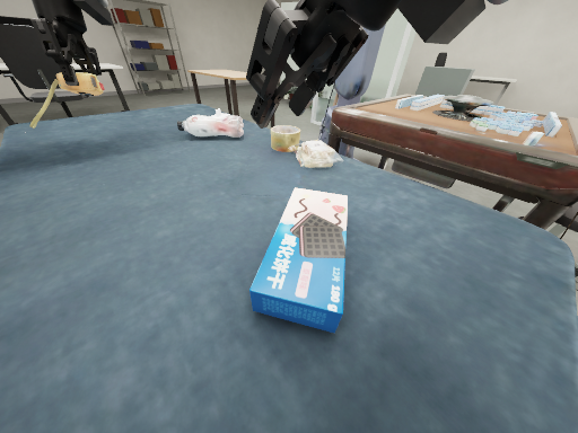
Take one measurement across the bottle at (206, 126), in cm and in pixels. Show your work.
Real span ~ 18.8 cm
Endpoints: (184, 126), (243, 126)
Span in the image = 243 - 184 = 59 px
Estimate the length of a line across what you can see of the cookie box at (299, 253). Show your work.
Real span ~ 9.4 cm
Endpoints: (269, 245), (345, 265)
Span in the image = sqrt((345 - 269)**2 + (265 - 245)**2) = 79 px
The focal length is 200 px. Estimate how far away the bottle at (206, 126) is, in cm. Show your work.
Depth = focal length * real span / span in the image = 200 * 18.8 / 59 = 63.7 cm
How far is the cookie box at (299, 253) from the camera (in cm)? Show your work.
Depth = focal length * real span / span in the image = 200 * 9.4 / 79 = 23.8 cm
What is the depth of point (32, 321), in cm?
21.6
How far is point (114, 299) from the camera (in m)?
0.238
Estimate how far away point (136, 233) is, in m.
0.322
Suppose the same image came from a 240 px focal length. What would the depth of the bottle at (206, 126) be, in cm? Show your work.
Depth = focal length * real span / span in the image = 240 * 18.8 / 59 = 76.5 cm
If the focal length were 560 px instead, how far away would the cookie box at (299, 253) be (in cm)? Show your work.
Depth = focal length * real span / span in the image = 560 * 9.4 / 79 = 66.6 cm
